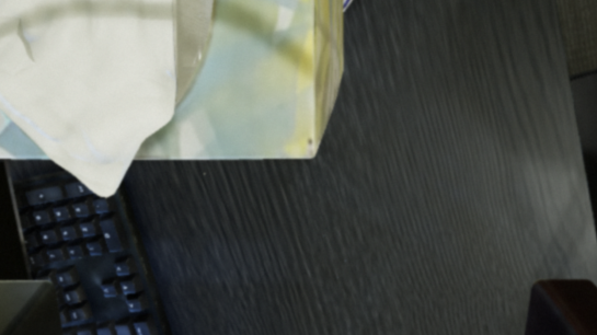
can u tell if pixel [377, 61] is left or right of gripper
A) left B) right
B)

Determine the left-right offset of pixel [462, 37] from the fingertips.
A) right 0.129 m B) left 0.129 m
A)

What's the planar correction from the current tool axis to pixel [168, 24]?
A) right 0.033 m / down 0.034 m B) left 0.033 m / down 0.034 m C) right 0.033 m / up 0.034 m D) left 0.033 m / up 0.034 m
D)

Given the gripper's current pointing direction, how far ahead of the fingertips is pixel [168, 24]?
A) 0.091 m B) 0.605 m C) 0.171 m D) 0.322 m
A)

